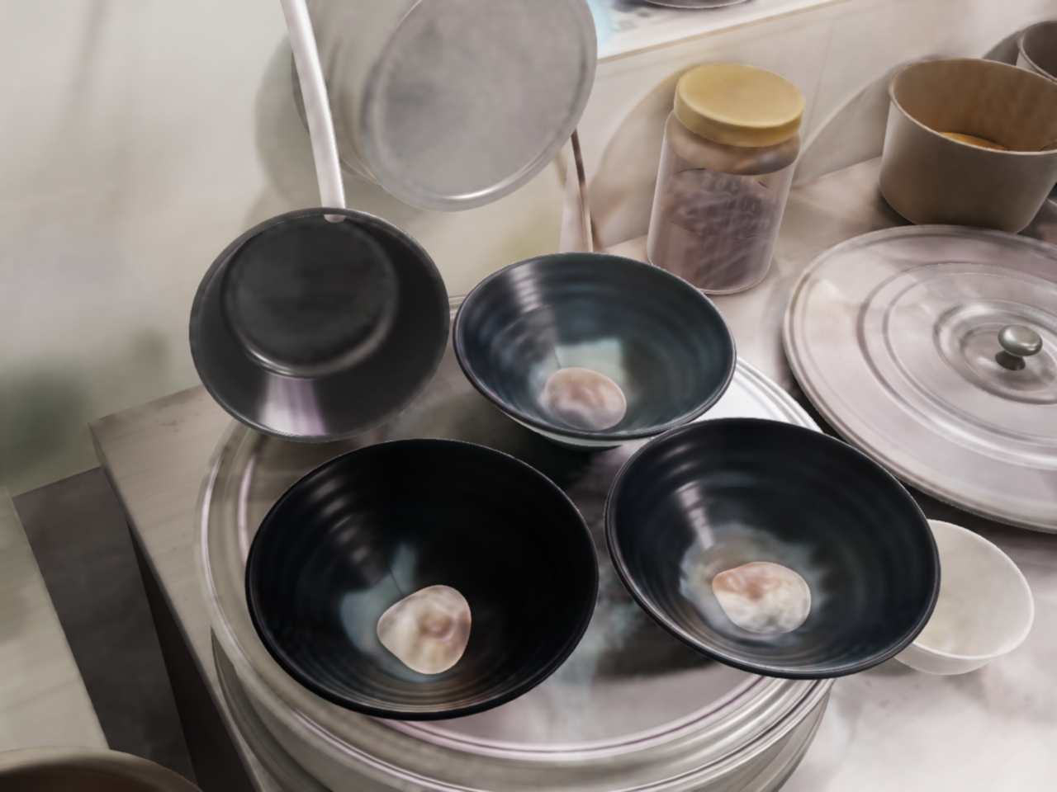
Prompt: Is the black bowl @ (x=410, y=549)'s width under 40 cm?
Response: yep

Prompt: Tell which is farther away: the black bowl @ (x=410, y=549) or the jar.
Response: I'd go with the jar.

